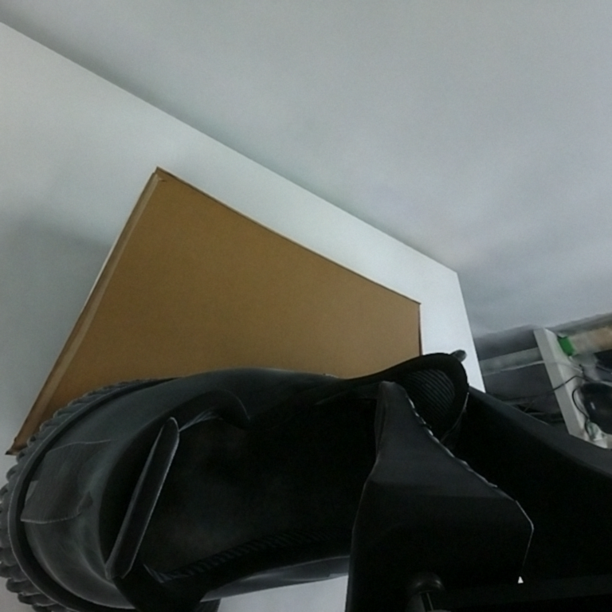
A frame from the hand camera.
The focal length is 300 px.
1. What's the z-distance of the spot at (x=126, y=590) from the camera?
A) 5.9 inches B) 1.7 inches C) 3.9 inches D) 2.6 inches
B)
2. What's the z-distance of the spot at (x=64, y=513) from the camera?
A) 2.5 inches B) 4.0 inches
A)
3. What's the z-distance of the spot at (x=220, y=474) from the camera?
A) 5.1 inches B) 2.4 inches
A)
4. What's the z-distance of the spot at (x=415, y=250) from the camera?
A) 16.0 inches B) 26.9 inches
B)
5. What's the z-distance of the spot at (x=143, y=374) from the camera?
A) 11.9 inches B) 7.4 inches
B)
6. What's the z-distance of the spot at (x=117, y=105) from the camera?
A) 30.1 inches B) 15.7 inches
B)
